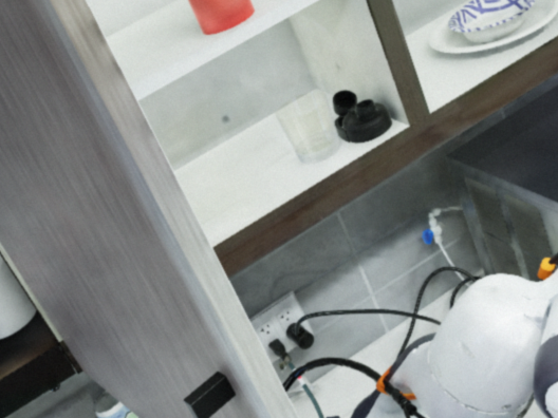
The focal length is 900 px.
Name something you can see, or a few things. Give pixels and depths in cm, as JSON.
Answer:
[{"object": "blue patterned bowl", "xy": [494, 21], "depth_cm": 153.1}, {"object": "clear container", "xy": [301, 128], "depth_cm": 131.3}]

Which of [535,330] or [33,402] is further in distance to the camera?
[33,402]

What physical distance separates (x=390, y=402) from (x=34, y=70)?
2.117 feet

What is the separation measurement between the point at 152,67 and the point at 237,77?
1.173ft

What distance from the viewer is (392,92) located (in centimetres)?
132.1

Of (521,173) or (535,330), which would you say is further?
(521,173)

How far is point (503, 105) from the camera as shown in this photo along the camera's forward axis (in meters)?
1.393

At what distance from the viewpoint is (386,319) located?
1.842 m

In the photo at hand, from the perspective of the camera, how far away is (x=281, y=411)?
641 mm

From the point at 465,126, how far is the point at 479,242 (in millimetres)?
422

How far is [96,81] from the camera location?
51.4cm

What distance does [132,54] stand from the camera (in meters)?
1.271

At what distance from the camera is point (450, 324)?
85.2 cm

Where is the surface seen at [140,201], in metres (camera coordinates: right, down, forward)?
(-0.089, -0.005, 0.576)

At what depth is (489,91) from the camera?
4.508 ft

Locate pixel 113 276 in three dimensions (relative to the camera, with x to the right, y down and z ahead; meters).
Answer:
(-0.138, 0.056, 0.753)

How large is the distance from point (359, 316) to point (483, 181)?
402 millimetres

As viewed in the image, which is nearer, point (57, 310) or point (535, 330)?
point (535, 330)
